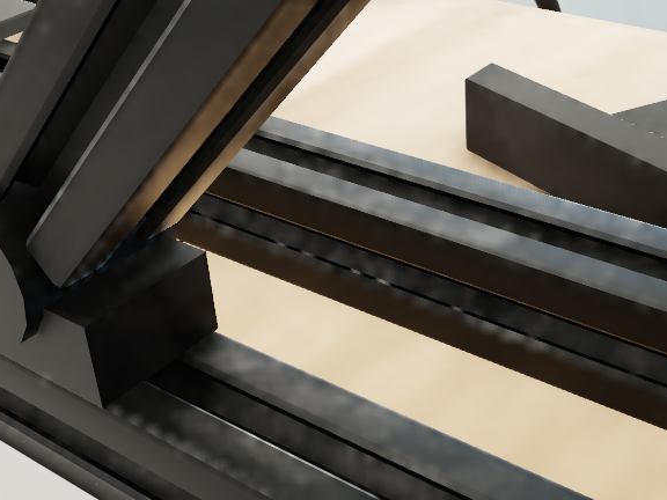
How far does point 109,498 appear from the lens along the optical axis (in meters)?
0.15

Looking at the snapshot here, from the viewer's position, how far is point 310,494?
4.90 inches

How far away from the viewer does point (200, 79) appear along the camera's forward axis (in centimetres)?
10.0

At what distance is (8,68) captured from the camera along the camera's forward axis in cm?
11.9

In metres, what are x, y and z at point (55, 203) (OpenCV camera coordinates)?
(-0.030, -0.005, 0.126)

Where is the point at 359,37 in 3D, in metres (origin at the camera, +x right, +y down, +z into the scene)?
(0.007, -0.055, 0.296)

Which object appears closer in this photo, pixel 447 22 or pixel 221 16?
pixel 221 16

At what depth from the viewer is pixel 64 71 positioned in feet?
0.37

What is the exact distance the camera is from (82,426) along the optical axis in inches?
5.75

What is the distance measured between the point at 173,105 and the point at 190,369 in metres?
0.05

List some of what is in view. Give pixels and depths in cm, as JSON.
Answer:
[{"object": "small dark bracket", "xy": [584, 147], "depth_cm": 20.3}]

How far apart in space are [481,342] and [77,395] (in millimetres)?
62

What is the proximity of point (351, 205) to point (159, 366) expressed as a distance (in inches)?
1.84

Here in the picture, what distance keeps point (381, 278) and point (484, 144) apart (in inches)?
2.12

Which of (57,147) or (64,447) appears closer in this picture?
(57,147)

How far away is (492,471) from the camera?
4.93 inches

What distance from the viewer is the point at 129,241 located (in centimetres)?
14.6

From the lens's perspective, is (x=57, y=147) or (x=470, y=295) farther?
(x=470, y=295)
